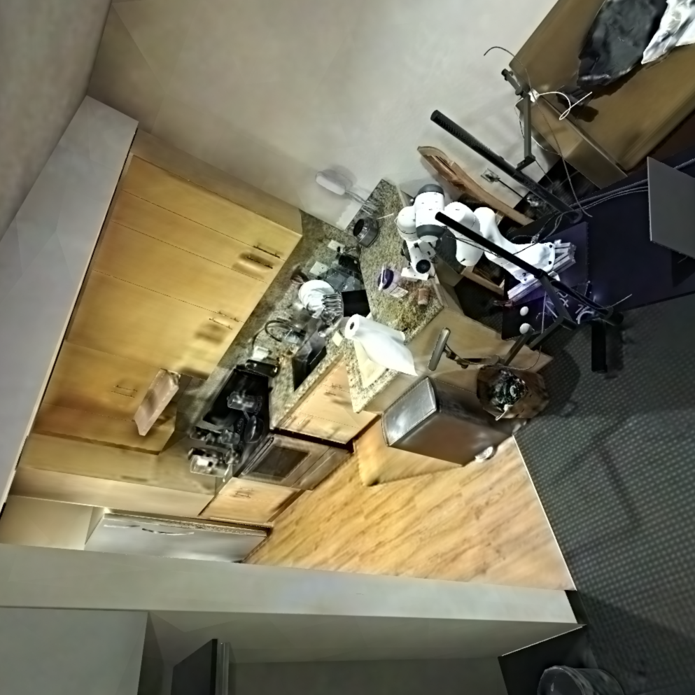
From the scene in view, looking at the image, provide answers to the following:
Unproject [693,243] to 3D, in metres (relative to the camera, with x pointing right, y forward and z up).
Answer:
(1.203, 1.660, 0.359)

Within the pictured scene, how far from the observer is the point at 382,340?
255.2cm

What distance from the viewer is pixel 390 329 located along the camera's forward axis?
2.63 m

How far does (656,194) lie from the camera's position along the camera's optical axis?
5.447 feet

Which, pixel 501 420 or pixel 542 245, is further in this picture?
pixel 501 420

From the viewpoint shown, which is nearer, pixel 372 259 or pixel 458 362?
pixel 458 362

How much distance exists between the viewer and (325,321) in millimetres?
3563

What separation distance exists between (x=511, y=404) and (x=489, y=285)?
79.4 cm

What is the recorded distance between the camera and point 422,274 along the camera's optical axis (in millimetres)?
2425

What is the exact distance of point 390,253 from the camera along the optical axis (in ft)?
10.00

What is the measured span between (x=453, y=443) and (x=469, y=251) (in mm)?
1418

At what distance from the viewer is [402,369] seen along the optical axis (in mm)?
2615

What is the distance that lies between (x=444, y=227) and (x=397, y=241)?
1.19 metres

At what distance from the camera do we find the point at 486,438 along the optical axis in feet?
9.94

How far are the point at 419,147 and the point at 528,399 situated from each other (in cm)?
165.4

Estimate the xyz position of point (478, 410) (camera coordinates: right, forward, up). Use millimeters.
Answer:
(810, 2939, -384)

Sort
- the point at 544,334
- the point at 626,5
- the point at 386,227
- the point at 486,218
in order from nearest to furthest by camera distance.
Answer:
the point at 544,334 → the point at 486,218 → the point at 626,5 → the point at 386,227
